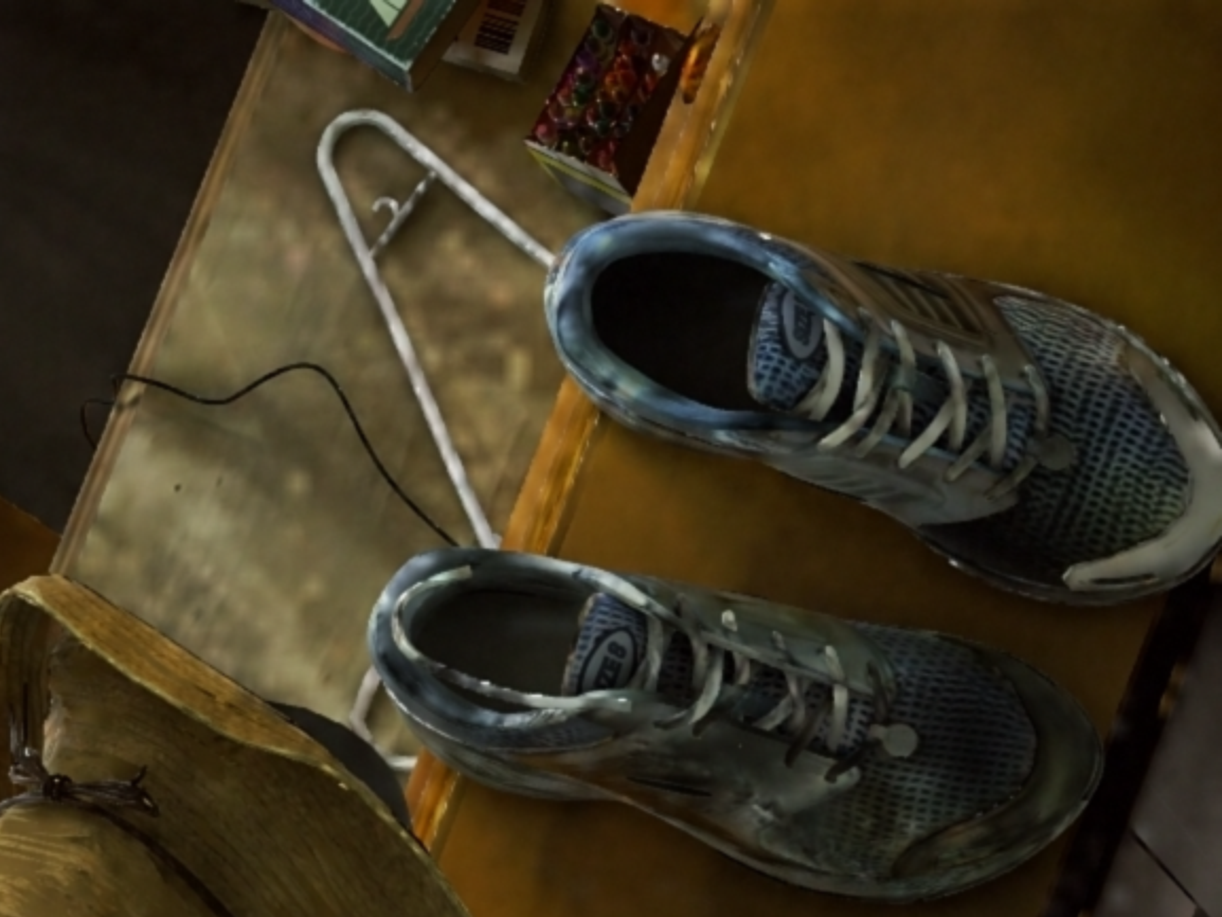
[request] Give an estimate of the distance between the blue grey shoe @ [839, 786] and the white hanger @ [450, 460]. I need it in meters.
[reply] 0.57 m
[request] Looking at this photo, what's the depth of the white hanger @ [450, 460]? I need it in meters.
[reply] 2.26 m
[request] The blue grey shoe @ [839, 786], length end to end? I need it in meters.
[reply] 0.26 m
